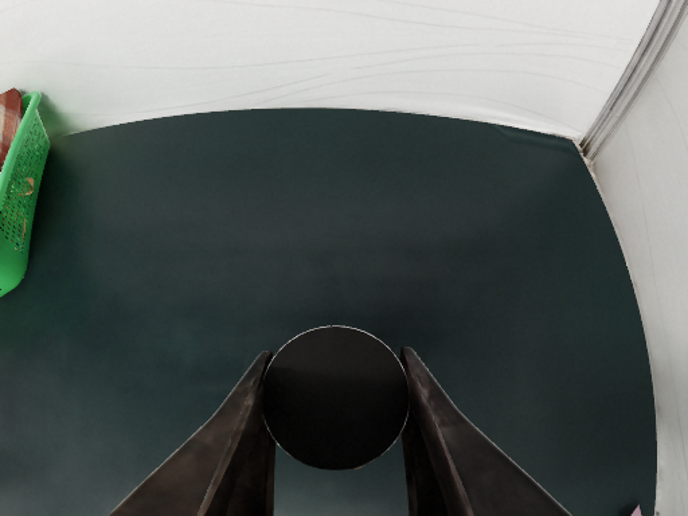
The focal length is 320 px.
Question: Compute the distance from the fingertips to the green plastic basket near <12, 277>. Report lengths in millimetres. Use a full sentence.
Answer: Measured from the fingertips, the green plastic basket near <12, 277> is 426 millimeters away.

